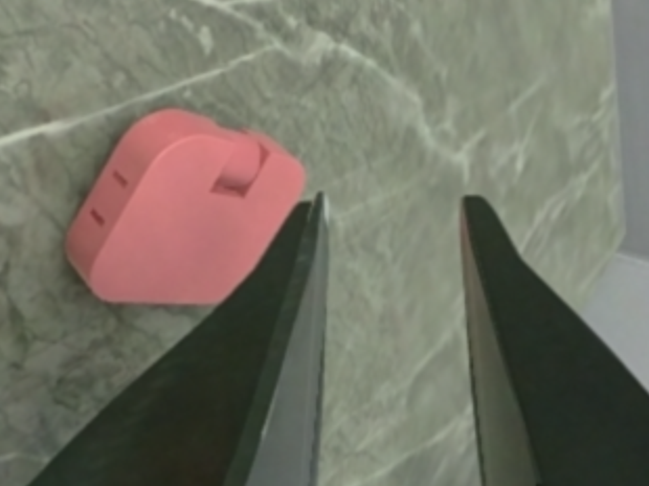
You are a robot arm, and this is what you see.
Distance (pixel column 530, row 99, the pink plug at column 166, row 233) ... 28.2 cm
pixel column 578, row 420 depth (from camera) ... 9.1 cm
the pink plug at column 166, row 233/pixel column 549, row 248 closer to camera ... the pink plug at column 166, row 233
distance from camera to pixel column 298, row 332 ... 11.5 cm
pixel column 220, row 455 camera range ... 9.1 cm
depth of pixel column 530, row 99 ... 44.8 cm
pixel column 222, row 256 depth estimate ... 26.0 cm
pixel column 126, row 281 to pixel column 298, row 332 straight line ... 13.4 cm
